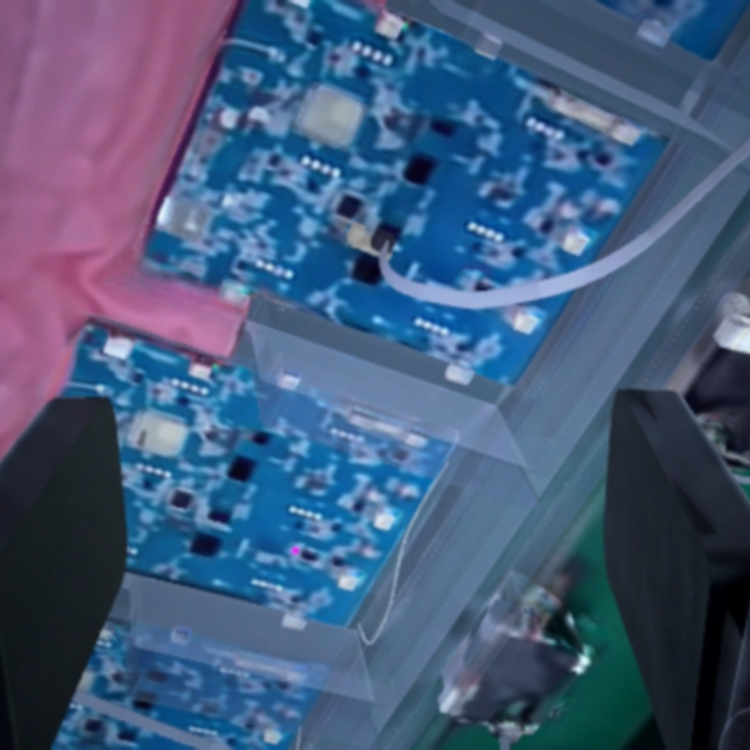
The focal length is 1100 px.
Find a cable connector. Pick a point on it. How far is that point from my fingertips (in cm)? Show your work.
Where the fingertips would meet: at (365, 459), depth: about 12.4 cm
Cable connector: at (366, 241), depth: about 36.3 cm
Forward = object depth - fingertip depth = 36.3 - 12.4 = 23.9 cm
Right of the fingertips: about -0.6 cm
Down from the fingertips: about -5.4 cm
Straight-line distance = sqrt(forward^2 + right^2 + down^2) = sqrt(23.9^2 + (-0.6)^2 + (-5.4)^2) = 24.5 cm
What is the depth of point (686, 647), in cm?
8.8
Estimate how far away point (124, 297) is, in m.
0.360
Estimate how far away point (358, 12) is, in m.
0.329
